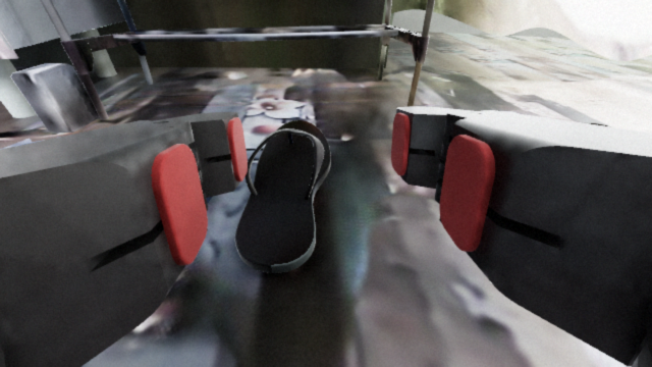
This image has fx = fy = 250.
Measured from the camera, is point (70, 18) farther than point (456, 33)? -> no
Which is nearer in depth, the black flip flop at (278, 199) or the shoe rack at (92, 44)? -> the black flip flop
Distance between the black flip flop at (278, 199) and the shoe rack at (92, 44) please -> 40.4 cm
If you measured straight from point (456, 33) to point (70, 18) with a ruler, what would you get? -> 173.7 cm
